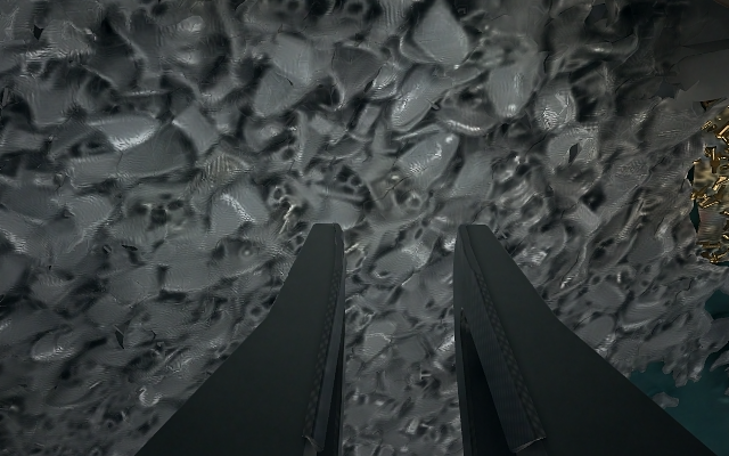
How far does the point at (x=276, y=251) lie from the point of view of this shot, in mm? 401
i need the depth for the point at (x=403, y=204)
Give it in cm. 38.2
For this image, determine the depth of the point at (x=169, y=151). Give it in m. 0.352
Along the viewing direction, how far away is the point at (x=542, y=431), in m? 0.086
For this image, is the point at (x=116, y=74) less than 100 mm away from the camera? no
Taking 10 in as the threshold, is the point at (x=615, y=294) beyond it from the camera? yes
